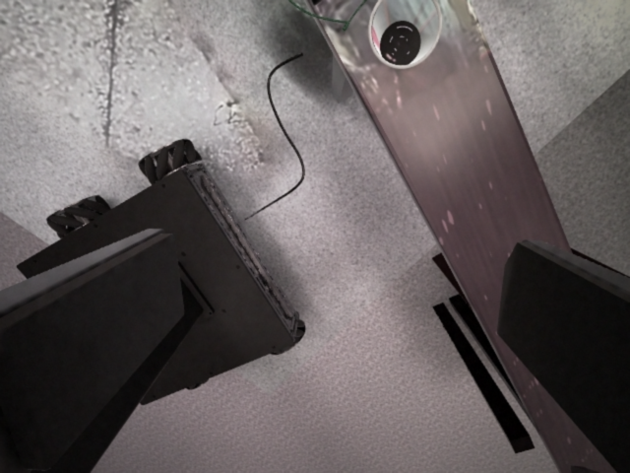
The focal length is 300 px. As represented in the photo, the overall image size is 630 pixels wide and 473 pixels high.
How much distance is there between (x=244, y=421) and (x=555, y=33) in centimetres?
172.8

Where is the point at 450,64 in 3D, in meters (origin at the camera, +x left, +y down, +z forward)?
(-0.165, -0.210, 0.367)

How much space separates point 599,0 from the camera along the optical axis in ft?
2.507

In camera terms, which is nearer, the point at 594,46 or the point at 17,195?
the point at 594,46

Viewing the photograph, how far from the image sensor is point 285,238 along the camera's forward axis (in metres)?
1.024

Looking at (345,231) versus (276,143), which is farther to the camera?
(345,231)

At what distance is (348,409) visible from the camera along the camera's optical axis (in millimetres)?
1267

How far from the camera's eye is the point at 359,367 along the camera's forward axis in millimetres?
1190

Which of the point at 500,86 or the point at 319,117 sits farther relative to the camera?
the point at 319,117

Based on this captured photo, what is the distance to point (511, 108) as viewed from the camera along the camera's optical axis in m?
0.380

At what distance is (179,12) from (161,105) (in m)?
0.251

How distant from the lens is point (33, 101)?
0.915m

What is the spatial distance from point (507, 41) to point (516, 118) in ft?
2.022

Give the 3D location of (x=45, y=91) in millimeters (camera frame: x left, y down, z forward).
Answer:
(810, -437, 903)

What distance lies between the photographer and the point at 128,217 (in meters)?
0.741

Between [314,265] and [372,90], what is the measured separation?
0.734 meters

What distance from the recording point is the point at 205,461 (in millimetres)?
1421

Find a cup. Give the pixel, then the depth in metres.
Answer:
[401, 41], 0.356 metres
